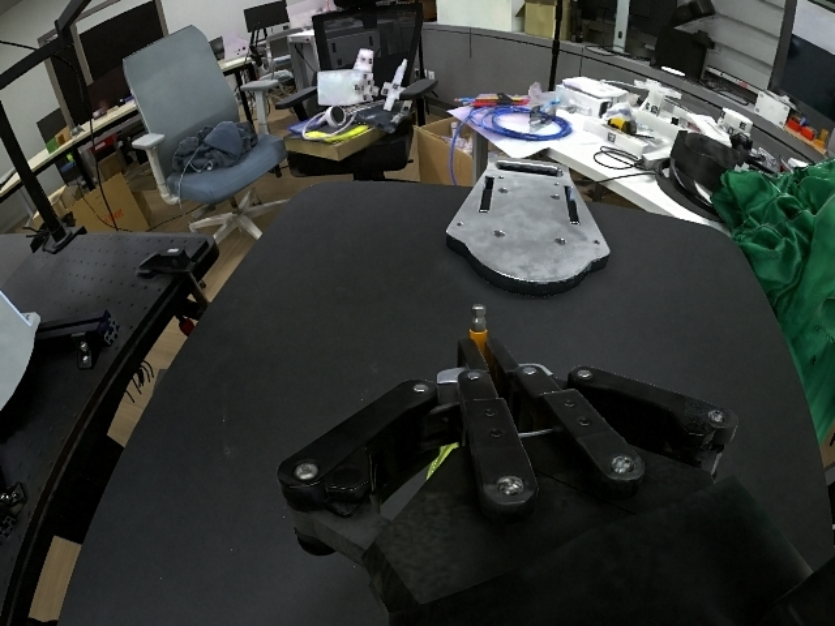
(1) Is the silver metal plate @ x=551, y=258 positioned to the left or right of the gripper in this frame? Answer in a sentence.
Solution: With respect to the fingers, the silver metal plate @ x=551, y=258 is located on the right.
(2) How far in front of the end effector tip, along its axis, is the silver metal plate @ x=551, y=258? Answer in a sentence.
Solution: The along-axis distance from the fingertips to the silver metal plate @ x=551, y=258 works out to 213 mm.
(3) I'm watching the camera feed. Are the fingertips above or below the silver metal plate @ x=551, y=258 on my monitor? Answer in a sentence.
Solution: In the photo, the fingertips are below the silver metal plate @ x=551, y=258.
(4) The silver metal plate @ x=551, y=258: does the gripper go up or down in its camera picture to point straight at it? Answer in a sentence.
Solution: In the gripper's camera frame, the direction toward the silver metal plate @ x=551, y=258 is up.
